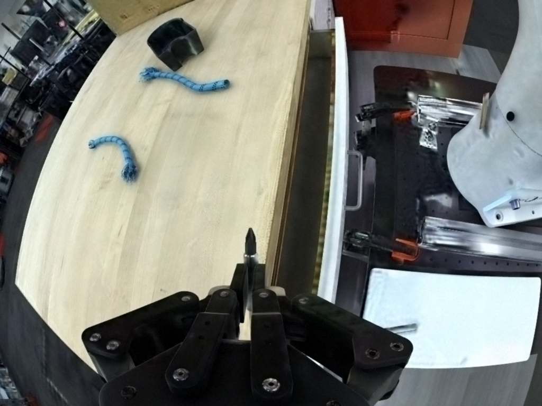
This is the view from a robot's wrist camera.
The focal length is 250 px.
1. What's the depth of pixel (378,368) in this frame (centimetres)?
6.8cm
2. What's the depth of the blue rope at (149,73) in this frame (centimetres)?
45.5cm
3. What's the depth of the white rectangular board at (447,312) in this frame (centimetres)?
28.4cm
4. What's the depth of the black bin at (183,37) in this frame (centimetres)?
39.7cm
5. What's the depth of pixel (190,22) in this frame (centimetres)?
53.3cm
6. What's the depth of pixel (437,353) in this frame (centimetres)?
26.7cm
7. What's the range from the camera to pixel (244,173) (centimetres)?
31.2cm
